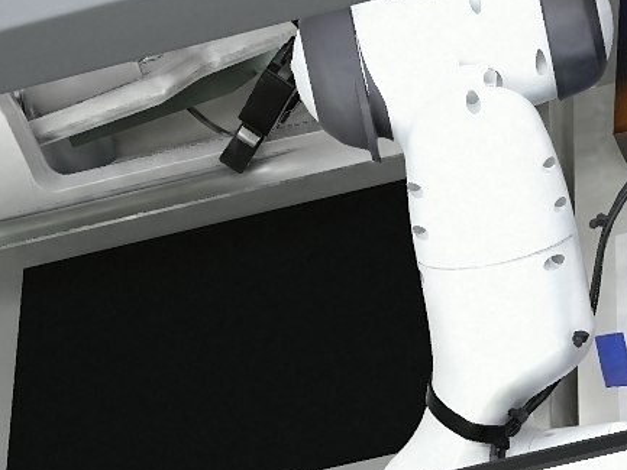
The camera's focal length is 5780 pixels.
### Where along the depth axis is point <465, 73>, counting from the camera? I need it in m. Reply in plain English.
The camera is 3.90 m from point <465, 73>.

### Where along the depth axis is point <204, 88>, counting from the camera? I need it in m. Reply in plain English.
The camera is 4.67 m from point <204, 88>.

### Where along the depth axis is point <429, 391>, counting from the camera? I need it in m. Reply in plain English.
The camera is 3.93 m from point <429, 391>.

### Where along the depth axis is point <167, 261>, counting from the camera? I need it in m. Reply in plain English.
The camera is 4.89 m from point <167, 261>.

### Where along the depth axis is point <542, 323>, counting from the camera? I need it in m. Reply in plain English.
The camera is 3.87 m from point <542, 323>.

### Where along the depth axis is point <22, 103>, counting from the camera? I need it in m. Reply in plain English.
The camera is 4.68 m from point <22, 103>.

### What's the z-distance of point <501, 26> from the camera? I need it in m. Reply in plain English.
It's roughly 3.90 m from the lens.

